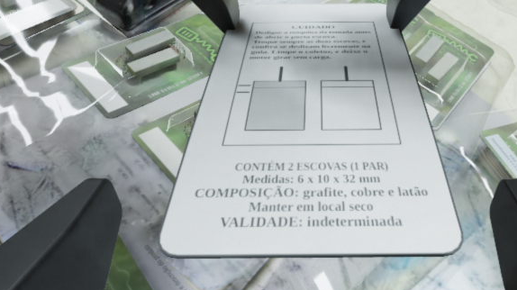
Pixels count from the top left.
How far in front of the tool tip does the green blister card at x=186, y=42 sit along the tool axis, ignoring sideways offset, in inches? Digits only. 8.5
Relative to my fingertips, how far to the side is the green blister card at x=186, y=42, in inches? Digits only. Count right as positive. -3.5
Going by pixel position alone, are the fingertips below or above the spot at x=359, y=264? above
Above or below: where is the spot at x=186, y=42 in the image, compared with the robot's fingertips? above
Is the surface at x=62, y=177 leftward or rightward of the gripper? left
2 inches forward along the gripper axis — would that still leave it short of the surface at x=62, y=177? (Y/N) Y
